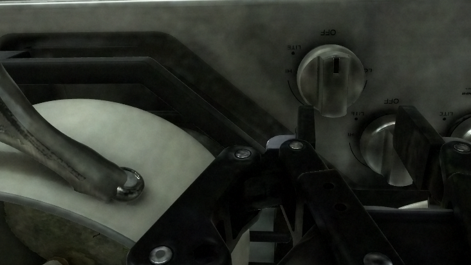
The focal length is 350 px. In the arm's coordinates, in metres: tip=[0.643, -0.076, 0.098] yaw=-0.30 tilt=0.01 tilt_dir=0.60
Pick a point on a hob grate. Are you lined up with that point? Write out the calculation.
Hob grate: pixel (67, 70)
Spot straight below the gripper: (339, 86)
Gap right in the image: about -0.172 m
Gap up in the image: about 0.008 m
Image right, in the arm's axes = (cos(yaw), sin(yaw)) = (cos(-0.30), sin(-0.30)) = (0.955, -0.296)
Image up, in the arm's axes = (-sin(yaw), cos(yaw)) = (0.296, 0.955)
Move = gap right * image right + gap up * image up = -0.172 * (0.955, -0.296) + 0.008 * (0.296, 0.955) = (-0.162, 0.059) m
Goal = tip + move = (0.643, -0.076) + (-0.162, 0.059) = (0.481, -0.017) m
Distance to move = sqrt((-0.162)^2 + 0.059^2) = 0.172 m
Lined up (within 0.02 m)? 0.172 >= 0.02, so no
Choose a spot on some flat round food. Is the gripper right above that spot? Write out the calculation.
Flat round food: pixel (60, 238)
Spot straight below the gripper: (339, 86)
Gap right in the image: about -0.204 m
Gap up in the image: about -0.123 m
Image right, in the arm's axes = (cos(yaw), sin(yaw)) = (cos(-0.30), sin(-0.30)) = (0.955, -0.296)
Image up, in the arm's axes = (-sin(yaw), cos(yaw)) = (0.296, 0.955)
Move = gap right * image right + gap up * image up = -0.204 * (0.955, -0.296) + (-0.123) * (0.296, 0.955) = (-0.231, -0.057) m
Goal = tip + move = (0.643, -0.076) + (-0.231, -0.057) = (0.412, -0.133) m
Distance to move = sqrt((-0.231)^2 + (-0.057)^2) = 0.238 m
Lined up (within 0.02 m)? 0.238 >= 0.02, so no
